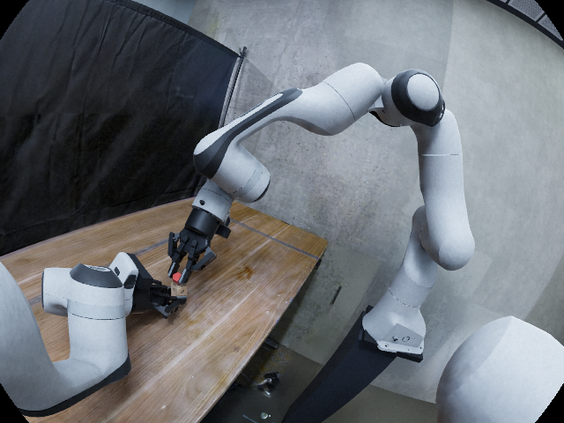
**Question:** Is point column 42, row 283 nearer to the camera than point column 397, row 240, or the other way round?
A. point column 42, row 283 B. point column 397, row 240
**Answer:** A.

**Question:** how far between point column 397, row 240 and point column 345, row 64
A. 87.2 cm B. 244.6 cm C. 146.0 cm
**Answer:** A.

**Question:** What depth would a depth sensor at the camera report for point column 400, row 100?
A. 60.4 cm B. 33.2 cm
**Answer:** B.

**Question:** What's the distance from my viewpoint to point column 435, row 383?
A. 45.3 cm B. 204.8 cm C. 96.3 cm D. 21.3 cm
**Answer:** C.

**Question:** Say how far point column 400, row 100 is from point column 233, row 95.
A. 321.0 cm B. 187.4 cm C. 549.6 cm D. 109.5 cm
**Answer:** D.

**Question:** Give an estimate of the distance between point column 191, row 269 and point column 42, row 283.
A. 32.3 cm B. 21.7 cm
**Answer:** A.

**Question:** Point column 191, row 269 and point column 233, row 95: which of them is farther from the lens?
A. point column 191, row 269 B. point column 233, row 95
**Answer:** B.

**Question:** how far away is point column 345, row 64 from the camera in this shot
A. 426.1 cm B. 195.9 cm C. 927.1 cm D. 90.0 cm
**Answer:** D.

